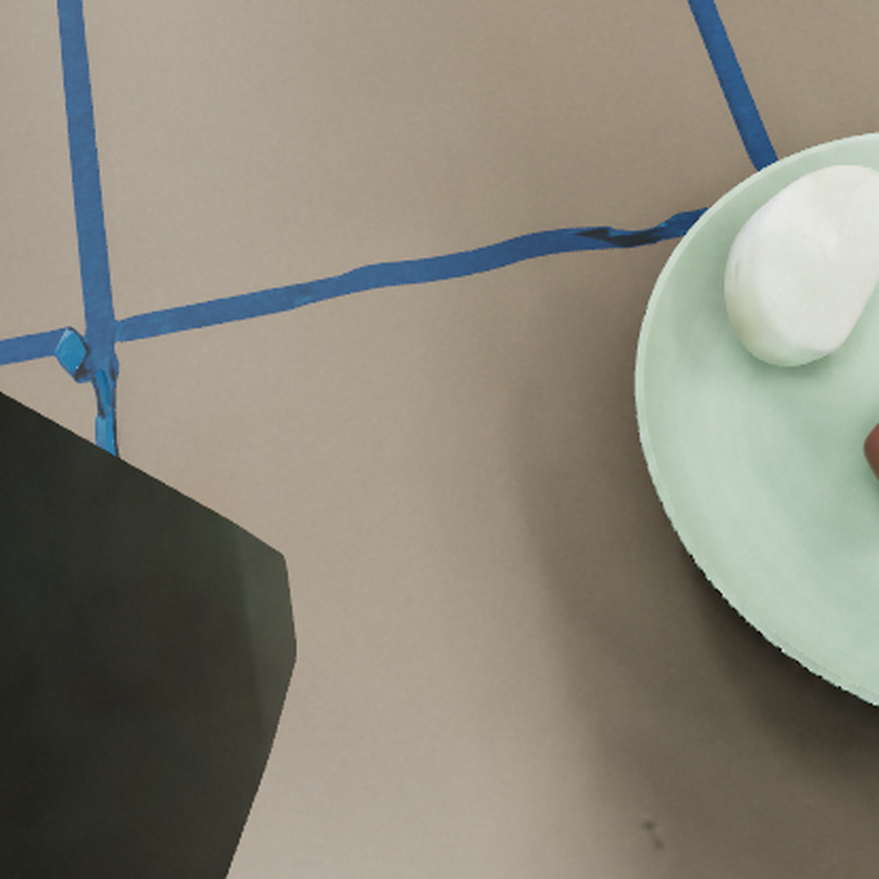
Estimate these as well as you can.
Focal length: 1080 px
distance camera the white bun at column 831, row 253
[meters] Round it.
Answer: approximately 0.32 m
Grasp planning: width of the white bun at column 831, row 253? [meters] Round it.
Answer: approximately 0.04 m
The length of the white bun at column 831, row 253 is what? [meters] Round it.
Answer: approximately 0.06 m
